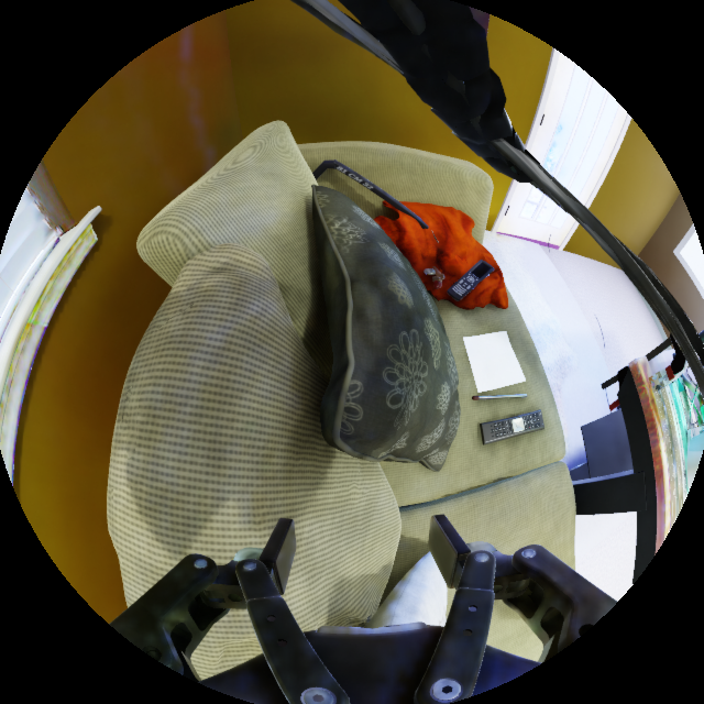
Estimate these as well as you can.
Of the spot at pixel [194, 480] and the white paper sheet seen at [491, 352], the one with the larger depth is the white paper sheet seen at [491, 352].
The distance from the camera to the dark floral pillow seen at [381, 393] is 22.1 centimetres.
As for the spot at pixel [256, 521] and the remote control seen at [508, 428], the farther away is the remote control seen at [508, 428].
